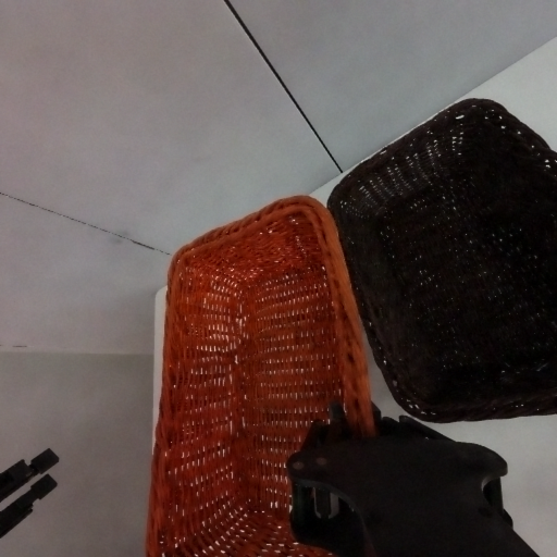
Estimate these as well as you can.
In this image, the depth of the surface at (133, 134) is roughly 0.346 m.
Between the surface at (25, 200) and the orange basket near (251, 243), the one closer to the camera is the orange basket near (251, 243).
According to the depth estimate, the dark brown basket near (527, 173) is 0.242 m from the camera.
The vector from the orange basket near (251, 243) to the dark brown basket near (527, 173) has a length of 0.268 m.
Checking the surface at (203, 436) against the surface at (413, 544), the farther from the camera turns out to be the surface at (203, 436).
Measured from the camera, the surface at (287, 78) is 0.320 m away.
